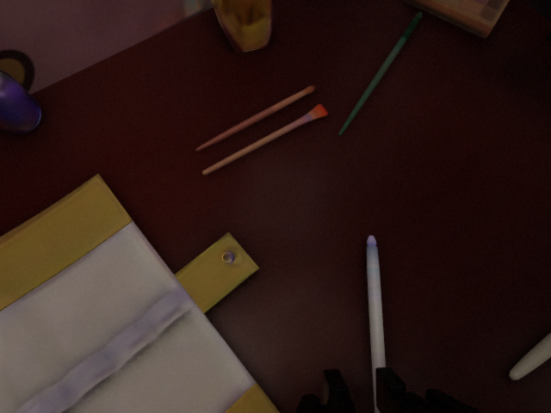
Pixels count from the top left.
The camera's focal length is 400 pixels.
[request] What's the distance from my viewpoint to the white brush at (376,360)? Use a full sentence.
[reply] The white brush at (376,360) has a depth from the camera of 23.1 cm.
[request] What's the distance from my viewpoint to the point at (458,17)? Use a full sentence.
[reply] The point at (458,17) has a depth from the camera of 34.7 cm.
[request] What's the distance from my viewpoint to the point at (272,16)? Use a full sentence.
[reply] The point at (272,16) has a depth from the camera of 31.0 cm.
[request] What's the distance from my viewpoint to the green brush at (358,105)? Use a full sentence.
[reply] The green brush at (358,105) has a depth from the camera of 31.0 cm.
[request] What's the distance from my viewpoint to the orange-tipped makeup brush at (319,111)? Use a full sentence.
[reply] The orange-tipped makeup brush at (319,111) has a depth from the camera of 30.5 cm.
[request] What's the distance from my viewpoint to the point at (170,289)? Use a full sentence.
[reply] The point at (170,289) has a depth from the camera of 24.4 cm.
